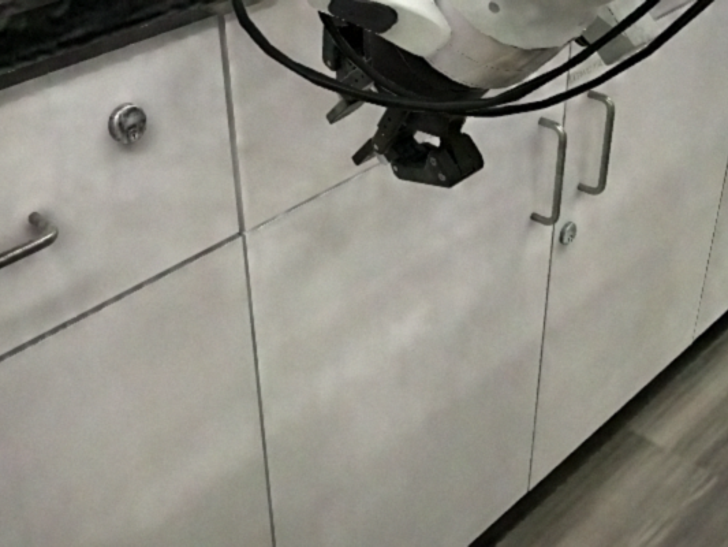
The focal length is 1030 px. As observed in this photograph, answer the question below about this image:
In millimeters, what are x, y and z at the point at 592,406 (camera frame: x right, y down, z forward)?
(290, 169, 1319)

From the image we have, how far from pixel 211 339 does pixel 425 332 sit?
0.270 metres

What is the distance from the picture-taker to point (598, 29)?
53.9 centimetres

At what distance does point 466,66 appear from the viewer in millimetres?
484

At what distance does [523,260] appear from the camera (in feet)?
3.413

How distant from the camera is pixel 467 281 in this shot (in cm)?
97.4

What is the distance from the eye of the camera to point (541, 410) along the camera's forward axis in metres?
1.209

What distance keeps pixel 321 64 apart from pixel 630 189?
0.552m

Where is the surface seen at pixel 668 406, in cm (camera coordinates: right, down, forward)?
(45.7, 20.0, 155.9)

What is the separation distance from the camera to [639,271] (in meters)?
1.268

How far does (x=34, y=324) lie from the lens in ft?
2.033

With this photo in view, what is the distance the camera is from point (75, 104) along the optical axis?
1.912 ft

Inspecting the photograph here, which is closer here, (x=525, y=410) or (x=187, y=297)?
(x=187, y=297)

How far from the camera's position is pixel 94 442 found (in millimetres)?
693

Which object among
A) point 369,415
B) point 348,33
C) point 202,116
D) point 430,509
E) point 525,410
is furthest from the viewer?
point 525,410

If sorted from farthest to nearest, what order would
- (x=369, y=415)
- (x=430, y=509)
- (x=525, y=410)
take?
(x=525, y=410) > (x=430, y=509) > (x=369, y=415)

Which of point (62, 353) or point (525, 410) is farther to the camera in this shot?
point (525, 410)

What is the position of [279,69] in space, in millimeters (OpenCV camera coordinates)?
(-57, -137, 690)

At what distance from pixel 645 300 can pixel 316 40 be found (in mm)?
749

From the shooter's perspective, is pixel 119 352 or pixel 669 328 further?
pixel 669 328

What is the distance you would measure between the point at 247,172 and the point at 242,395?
0.605ft

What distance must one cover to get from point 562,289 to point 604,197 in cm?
10.9

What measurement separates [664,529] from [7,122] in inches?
42.47
